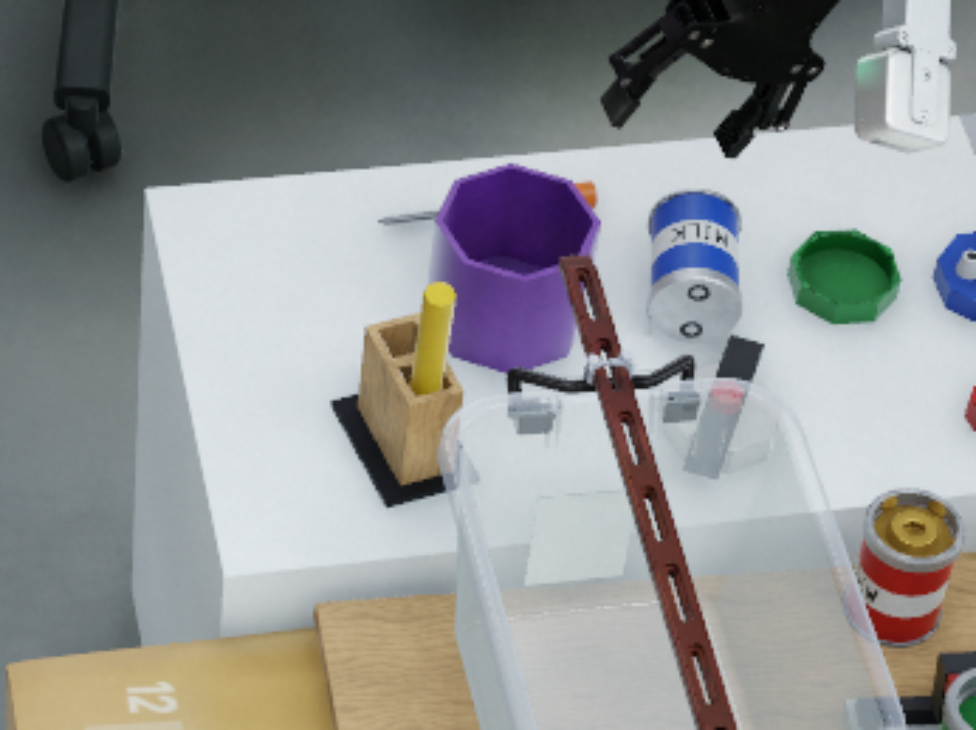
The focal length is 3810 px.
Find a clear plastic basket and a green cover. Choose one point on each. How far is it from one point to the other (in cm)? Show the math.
Clear plastic basket: pixel (641, 722), depth ≈ 201.3 cm
Green cover: pixel (861, 286), depth ≈ 219.7 cm
Gap across the image ≈ 28.4 cm
Depth gap = 219.7 − 201.3 = 18.4 cm
Straight-line distance = √(gap across the image² + depth gap²) = √(28.4² + 18.4²) = 33.8 cm
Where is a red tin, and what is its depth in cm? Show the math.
Position in the image: (901, 598)
Opposite edges: (857, 556), (949, 579)
Apparent size = √((949 − 857)² + (579 − 556)²) = 95 px
True size ≈ 5.0 cm
Distance from the camera = focal length × true size / apparent size = 3810 × 5.0 / 95 = 200.5 cm
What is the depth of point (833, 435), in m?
2.125
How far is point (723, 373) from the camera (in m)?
2.119
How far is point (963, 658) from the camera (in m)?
1.988
